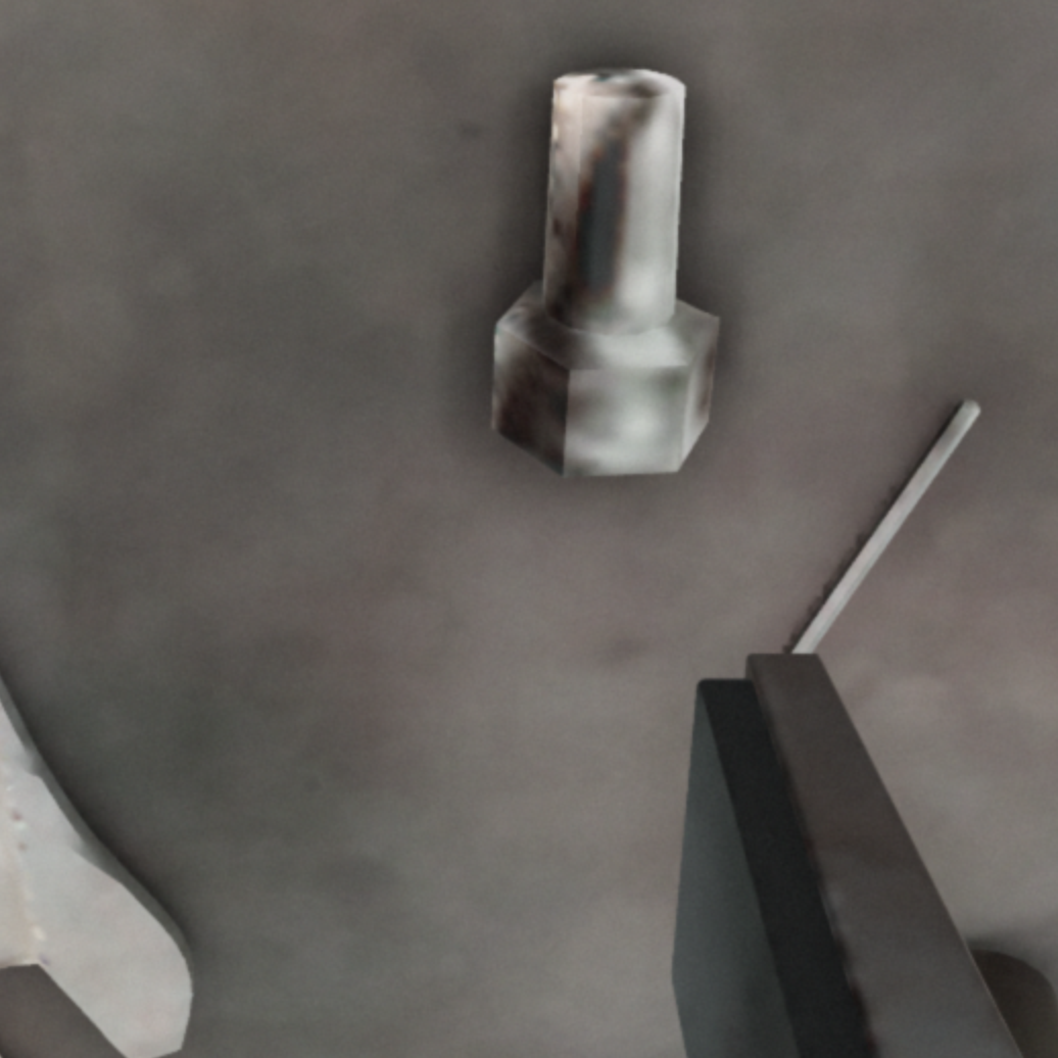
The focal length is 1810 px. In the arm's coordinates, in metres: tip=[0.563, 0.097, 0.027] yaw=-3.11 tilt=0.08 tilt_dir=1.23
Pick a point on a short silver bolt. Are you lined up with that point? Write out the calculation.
Short silver bolt: at (609, 358)
Where the gripper would land: (356, 436)
Offset right in the image ~ 0.018 m
Offset up in the image ~ 0.015 m
Image right, in the arm's axes = (cos(yaw), sin(yaw)) = (cos(-3.11), sin(-3.11)) = (-1.000, -0.032)
Image up, in the arm's axes = (-sin(yaw), cos(yaw)) = (0.032, -1.000)
Move = offset right * image right + offset up * image up = 0.018 * (-1.000, -0.032) + 0.015 * (0.032, -1.000) = (-0.018, -0.016) m
New position = tip + move = (0.563, 0.097) + (-0.018, -0.016) = (0.545, 0.081) m
Distance to move = sqrt((-0.018)**2 + (-0.016)**2) = 0.024 m
Lined up (within 0.02 m)? 0.024 >= 0.02, so no
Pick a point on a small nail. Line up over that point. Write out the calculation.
Small nail: at (826, 607)
Where the gripper would land: (356, 436)
Offset right in the image ~ 0.040 m
Offset up in the image ~ -0.015 m
Image right, in the arm's axes = (cos(yaw), sin(yaw)) = (cos(-3.11), sin(-3.11)) = (-1.000, -0.032)
Image up, in the arm's axes = (-sin(yaw), cos(yaw)) = (0.032, -1.000)
Move = offset right * image right + offset up * image up = 0.040 * (-1.000, -0.032) + (-0.015) * (0.032, -1.000) = (-0.040, 0.014) m
New position = tip + move = (0.563, 0.097) + (-0.040, 0.014) = (0.523, 0.111) m
Distance to move = sqrt((-0.040)**2 + 0.014**2) = 0.042 m
Lined up already (within 0.02 m)? 0.042 >= 0.02, so no
